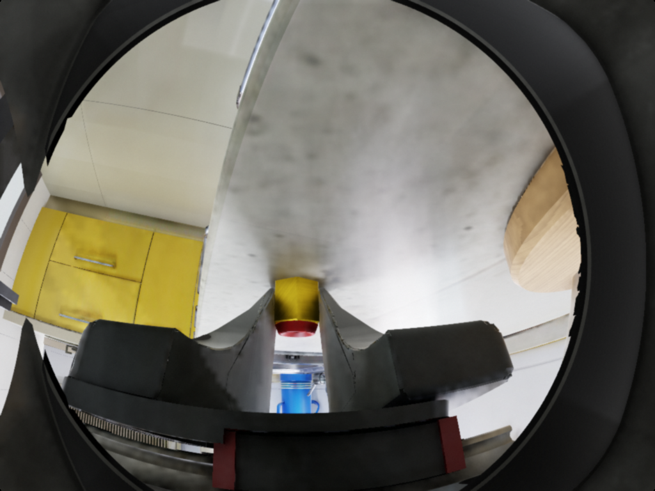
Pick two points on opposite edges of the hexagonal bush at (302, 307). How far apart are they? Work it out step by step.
True size ~ 2.2 cm
Opposite edges: (274, 307), (319, 307)
Size in the image = 319 - 274 = 45 px
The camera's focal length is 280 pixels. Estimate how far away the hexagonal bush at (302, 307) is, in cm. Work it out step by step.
Distance = focal length * true size / size in the image = 280 * 2.2 / 45 = 13.7 cm
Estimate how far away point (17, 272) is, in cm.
83.3
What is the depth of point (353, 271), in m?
0.132
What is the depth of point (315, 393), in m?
1.262
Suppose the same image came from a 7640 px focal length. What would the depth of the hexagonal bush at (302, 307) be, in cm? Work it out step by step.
Distance = focal length * true size / size in the image = 7640 * 2.2 / 45 = 373.5 cm
